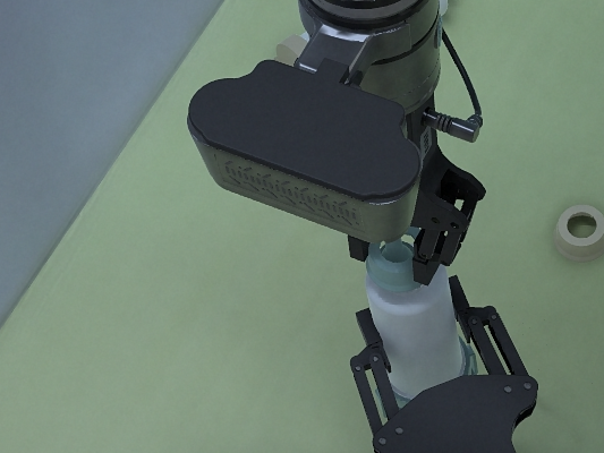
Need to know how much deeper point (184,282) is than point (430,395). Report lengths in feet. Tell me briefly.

Looks like 0.8ft.

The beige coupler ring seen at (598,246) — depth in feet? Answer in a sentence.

Its depth is about 4.4ft.

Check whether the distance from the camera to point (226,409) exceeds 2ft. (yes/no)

yes

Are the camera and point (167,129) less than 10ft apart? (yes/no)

yes

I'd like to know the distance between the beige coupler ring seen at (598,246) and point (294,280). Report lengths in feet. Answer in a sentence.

I get 0.6ft.

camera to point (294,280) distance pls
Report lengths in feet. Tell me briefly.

About 4.5ft.

